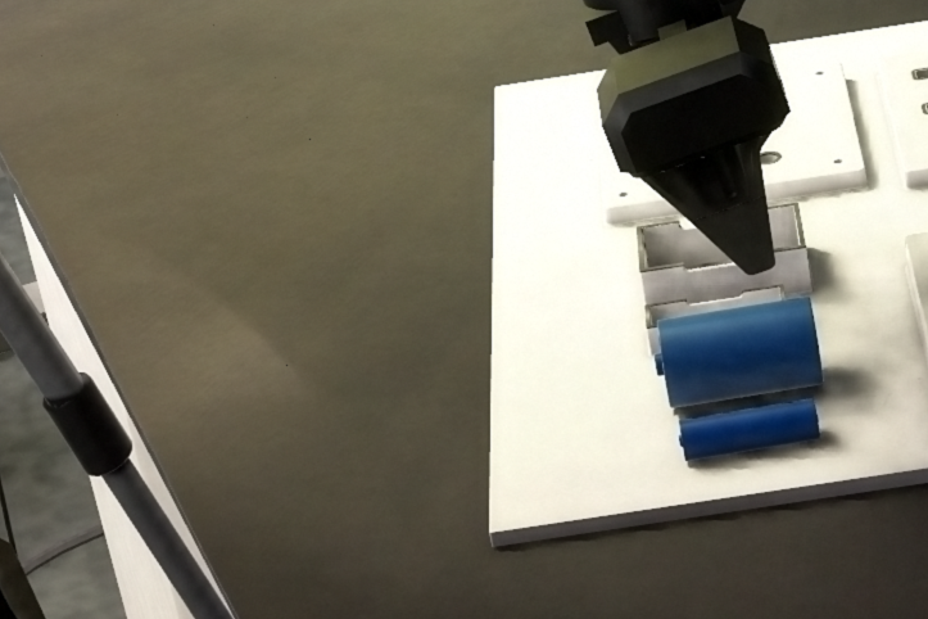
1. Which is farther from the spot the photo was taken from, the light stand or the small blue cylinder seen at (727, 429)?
light stand
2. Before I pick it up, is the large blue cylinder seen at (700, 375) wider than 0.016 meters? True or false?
true
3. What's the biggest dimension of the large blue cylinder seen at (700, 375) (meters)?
0.06
